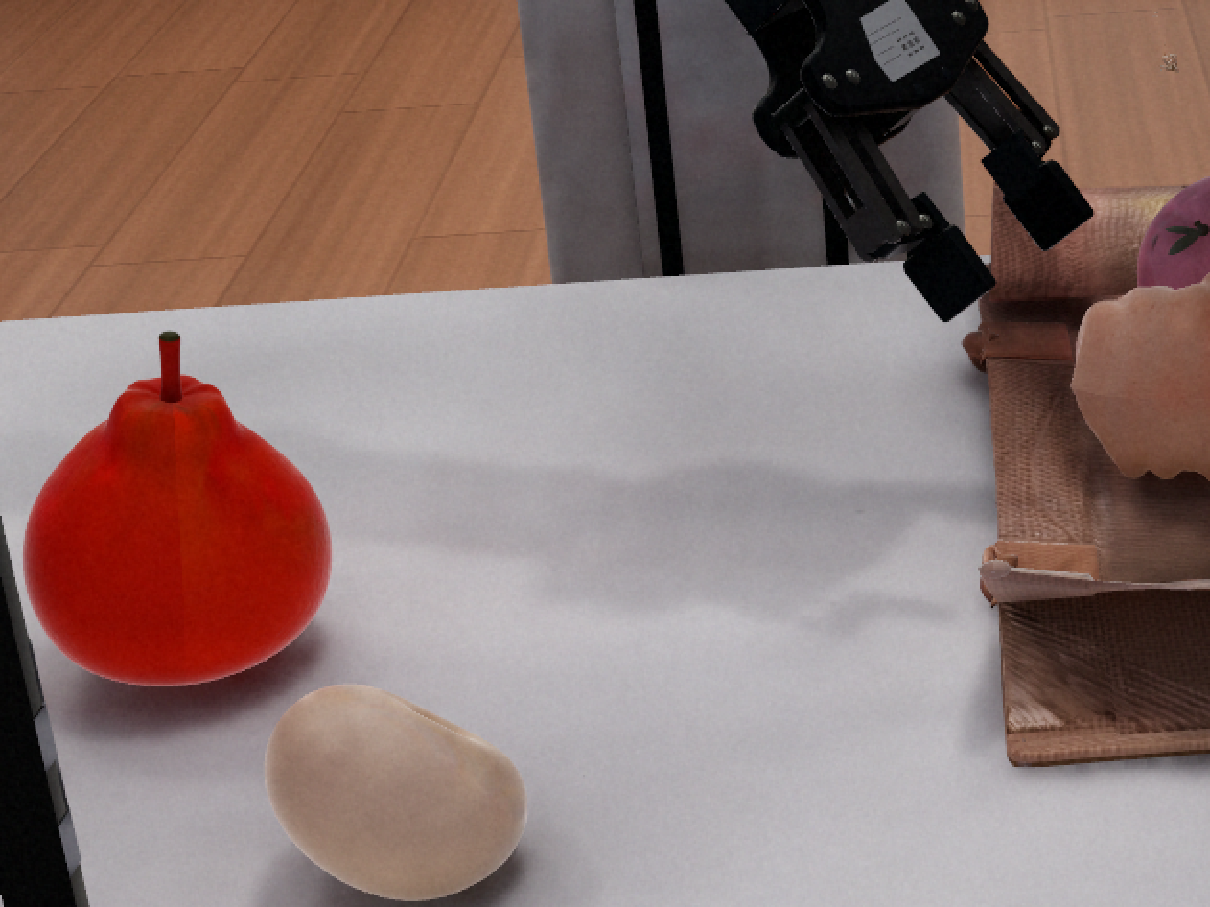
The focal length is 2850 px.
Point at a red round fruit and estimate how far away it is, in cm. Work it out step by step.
Pixel: (123, 570)
Edge pixels: (51, 642), (272, 446)
Size in the image = √((272 - 51)² + (642 - 446)²) = 295 px
Real size ≈ 8.0 cm
Depth = focal length × real size / size in the image = 2850 × 8.0 / 295 = 77.3 cm
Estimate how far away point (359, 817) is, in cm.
65.5
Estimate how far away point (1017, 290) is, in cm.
96.9
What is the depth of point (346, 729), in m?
0.660
